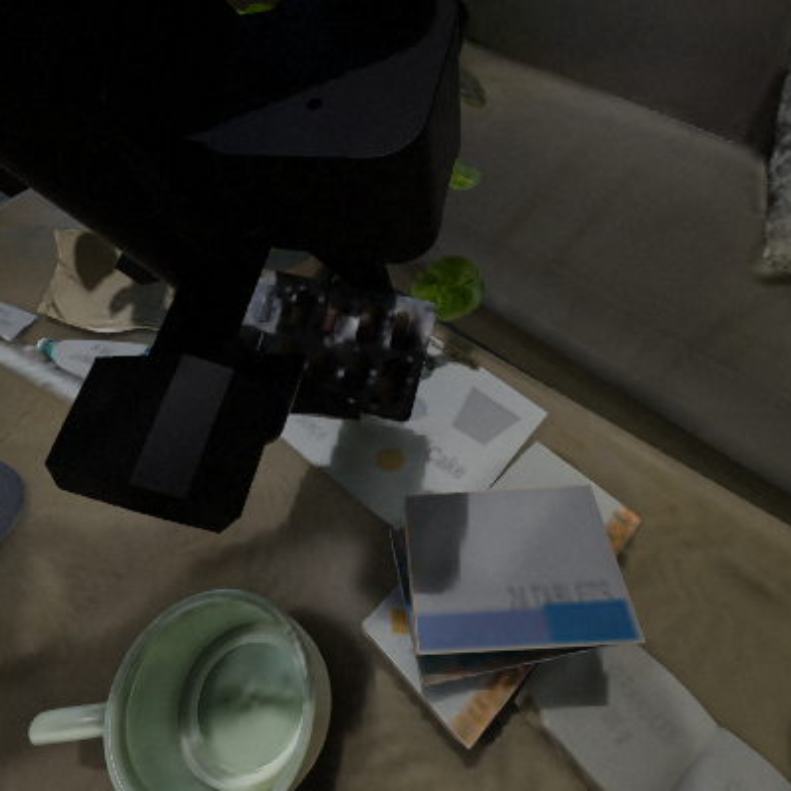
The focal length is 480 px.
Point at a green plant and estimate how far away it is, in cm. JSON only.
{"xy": [459, 291], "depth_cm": 36.7}
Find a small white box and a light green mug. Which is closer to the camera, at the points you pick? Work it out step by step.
Small white box: pixel (566, 592), depth ~ 21.9 cm
Light green mug: pixel (218, 697), depth ~ 28.9 cm
Comparison: 21.9 < 28.9
Closer to the camera: small white box
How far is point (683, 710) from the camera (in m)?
0.27
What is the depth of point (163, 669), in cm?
26.6
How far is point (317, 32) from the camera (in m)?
0.10
